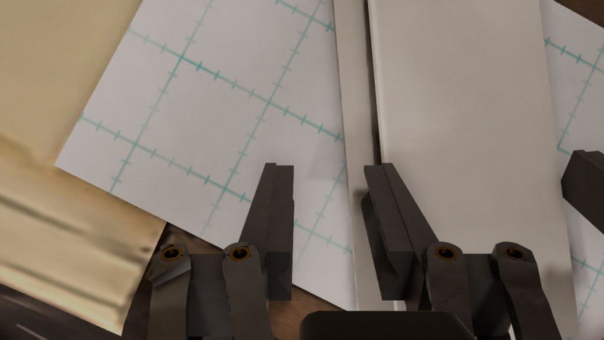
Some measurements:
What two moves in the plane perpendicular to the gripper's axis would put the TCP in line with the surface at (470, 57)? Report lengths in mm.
69 millimeters right; 46 millimeters up
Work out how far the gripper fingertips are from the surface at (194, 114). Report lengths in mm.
~79 millimeters
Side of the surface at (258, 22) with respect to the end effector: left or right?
left
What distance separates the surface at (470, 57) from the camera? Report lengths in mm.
~189 millimeters
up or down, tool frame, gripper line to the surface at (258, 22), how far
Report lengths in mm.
58 millimeters up
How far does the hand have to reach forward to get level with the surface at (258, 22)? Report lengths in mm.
~67 millimeters
